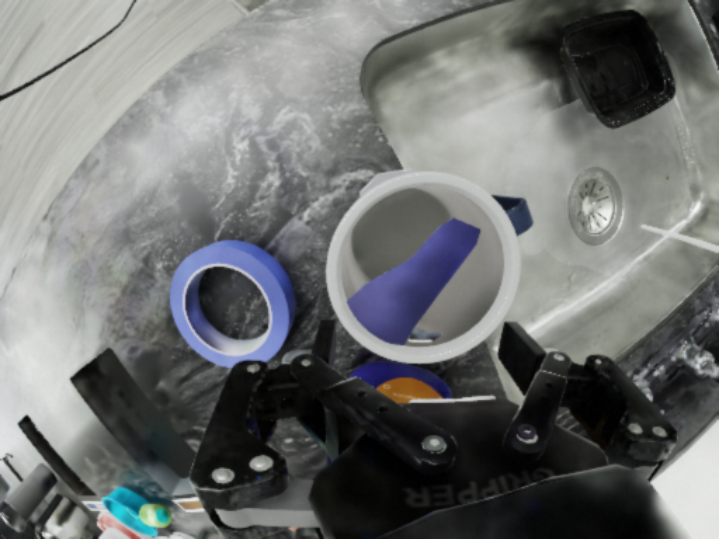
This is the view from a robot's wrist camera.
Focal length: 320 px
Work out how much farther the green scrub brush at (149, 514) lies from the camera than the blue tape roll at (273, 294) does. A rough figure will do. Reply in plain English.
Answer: The additional distance from the camera to the green scrub brush at (149, 514), beyond the blue tape roll at (273, 294), is 6 cm.
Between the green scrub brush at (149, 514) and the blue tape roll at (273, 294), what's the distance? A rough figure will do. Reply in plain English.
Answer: A straight line from the green scrub brush at (149, 514) to the blue tape roll at (273, 294) would be 42 cm long.
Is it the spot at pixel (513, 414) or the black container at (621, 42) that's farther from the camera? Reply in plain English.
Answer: Looking at the spot at pixel (513, 414) and the black container at (621, 42), the one further back is the black container at (621, 42).
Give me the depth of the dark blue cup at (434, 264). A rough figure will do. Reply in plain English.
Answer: The camera is separated from the dark blue cup at (434, 264) by 15 cm.
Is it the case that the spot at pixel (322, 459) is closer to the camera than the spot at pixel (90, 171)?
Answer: No
